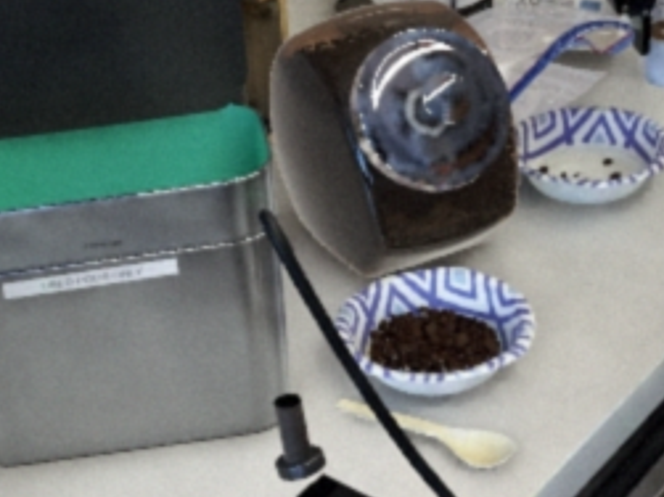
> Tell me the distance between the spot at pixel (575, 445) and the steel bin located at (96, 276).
Approx. 36.0 cm
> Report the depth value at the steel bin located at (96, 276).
Approx. 108.5 cm
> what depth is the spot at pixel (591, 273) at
Approx. 133.9 cm
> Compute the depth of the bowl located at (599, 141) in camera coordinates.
Approx. 150.8 cm
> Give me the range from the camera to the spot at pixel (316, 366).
Approx. 124.8 cm
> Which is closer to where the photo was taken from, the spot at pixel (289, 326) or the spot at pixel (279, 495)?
The spot at pixel (279, 495)
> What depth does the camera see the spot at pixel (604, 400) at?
Approx. 119.1 cm
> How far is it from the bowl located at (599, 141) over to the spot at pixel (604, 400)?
Approx. 38.3 cm
